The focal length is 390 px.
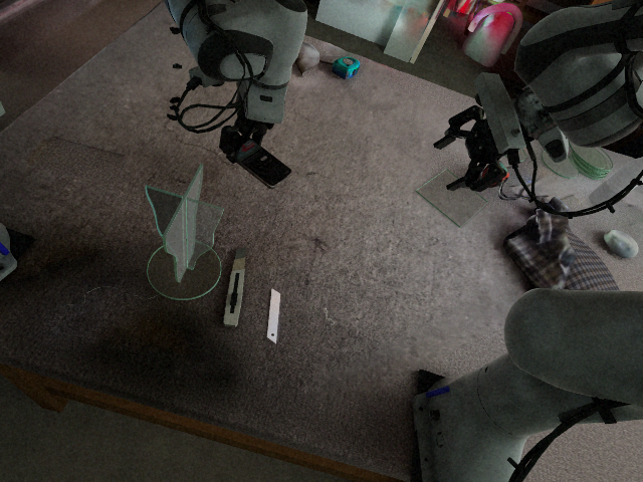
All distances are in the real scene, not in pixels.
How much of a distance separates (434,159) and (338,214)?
1.328 feet

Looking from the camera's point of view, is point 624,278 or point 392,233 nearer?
point 392,233

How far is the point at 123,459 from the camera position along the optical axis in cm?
120.0

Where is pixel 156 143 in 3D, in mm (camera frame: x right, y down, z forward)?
(-377, -223, 901)

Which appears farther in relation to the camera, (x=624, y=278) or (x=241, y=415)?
(x=624, y=278)

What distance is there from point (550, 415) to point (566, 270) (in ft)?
1.75

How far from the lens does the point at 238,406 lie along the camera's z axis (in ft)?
2.05

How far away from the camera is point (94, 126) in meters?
0.88

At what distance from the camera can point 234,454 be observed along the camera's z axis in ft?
4.21

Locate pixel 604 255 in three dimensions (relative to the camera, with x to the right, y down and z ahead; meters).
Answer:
(0.779, 0.040, 1.088)

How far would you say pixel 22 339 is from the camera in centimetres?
60.0

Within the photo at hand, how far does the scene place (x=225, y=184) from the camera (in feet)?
2.89

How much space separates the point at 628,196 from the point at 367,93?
36.48 inches

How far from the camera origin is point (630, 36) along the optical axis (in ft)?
1.23

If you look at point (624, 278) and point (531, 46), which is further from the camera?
point (624, 278)

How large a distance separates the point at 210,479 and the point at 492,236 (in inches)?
43.66

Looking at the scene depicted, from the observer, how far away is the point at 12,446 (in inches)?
45.29
